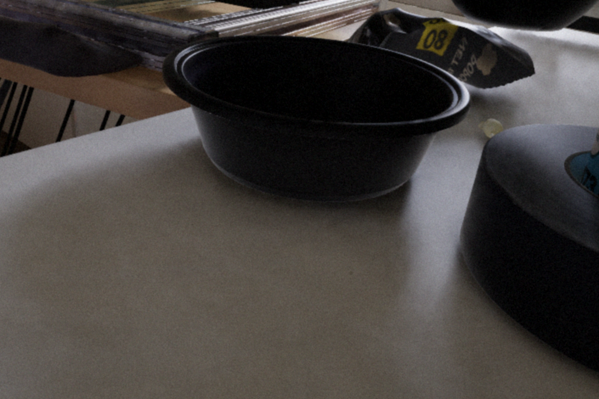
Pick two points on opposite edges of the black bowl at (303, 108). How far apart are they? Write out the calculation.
Physical size ≈ 12.1 cm
Edges: (190, 105), (437, 133)
Size in pixels = √((437 - 190)² + (133 - 105)²) = 249 px
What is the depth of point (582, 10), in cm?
28.8
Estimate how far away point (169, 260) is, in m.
0.23
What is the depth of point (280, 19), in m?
0.56
